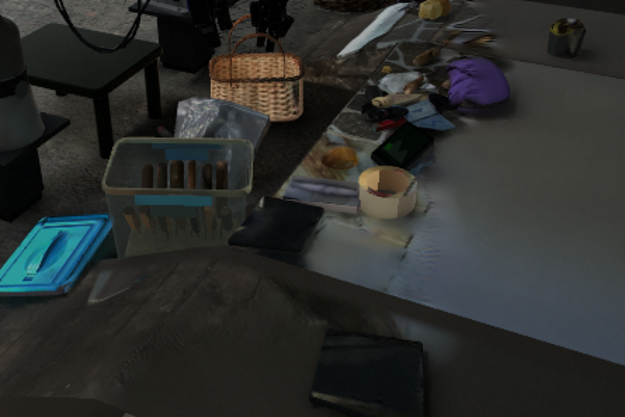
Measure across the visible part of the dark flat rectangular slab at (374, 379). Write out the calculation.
True span ≈ 14.1 cm
Edge pixels: (317, 364), (423, 392)
Apparent span = √((423 - 317)² + (392 - 364)²) = 110 px
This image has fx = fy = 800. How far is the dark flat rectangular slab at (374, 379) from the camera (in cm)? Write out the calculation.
Depth = focal length × true span / apparent span = 800 × 14.1 / 110 = 102.5 cm
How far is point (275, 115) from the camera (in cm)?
196.7
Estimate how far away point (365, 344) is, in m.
1.095
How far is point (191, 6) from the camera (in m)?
1.204
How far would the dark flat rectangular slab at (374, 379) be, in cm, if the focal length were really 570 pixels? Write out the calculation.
Depth = focal length × true span / apparent span = 570 × 14.1 / 110 = 73.1 cm
